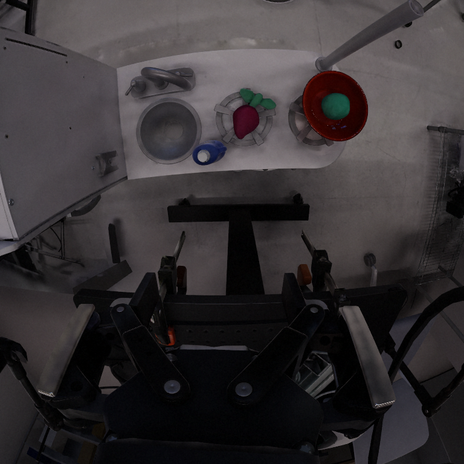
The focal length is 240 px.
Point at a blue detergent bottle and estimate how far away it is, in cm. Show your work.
Location: (216, 146)
Edges: (192, 157), (225, 146)
Span in pixels = √((225 − 192)² + (157 − 146)²) = 35 px
Real span ≈ 7.2 cm
Distance from the camera = focal length × real span ÷ span in pixels = 240 × 7.2 ÷ 35 = 49.4 cm
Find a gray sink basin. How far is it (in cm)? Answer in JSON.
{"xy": [180, 127], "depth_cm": 57.7}
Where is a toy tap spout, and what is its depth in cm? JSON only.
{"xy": [157, 73], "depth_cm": 33.1}
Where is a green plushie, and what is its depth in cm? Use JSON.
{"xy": [329, 106], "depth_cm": 42.6}
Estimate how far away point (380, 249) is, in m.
1.145
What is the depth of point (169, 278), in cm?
36.1
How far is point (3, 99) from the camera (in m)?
0.166
